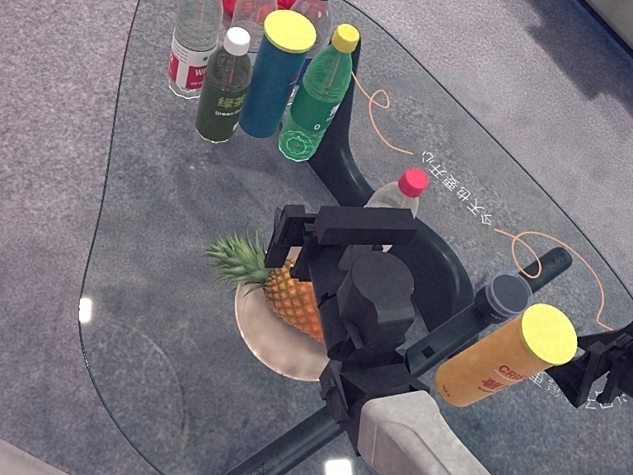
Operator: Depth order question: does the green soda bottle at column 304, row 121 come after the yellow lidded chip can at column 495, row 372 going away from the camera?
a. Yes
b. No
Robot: a. Yes
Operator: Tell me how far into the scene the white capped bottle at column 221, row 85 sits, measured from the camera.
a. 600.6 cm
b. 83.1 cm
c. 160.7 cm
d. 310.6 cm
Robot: b. 83.1 cm
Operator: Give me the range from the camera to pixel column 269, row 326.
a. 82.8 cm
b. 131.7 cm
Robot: a. 82.8 cm
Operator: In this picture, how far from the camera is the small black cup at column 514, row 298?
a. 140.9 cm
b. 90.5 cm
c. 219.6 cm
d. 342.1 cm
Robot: b. 90.5 cm
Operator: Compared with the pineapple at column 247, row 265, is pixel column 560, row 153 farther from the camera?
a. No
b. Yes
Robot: b. Yes
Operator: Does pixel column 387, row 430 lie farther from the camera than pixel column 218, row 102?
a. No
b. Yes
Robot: a. No
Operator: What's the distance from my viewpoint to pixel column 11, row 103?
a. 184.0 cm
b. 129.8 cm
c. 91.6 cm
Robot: b. 129.8 cm
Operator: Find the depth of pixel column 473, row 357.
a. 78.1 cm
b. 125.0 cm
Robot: a. 78.1 cm
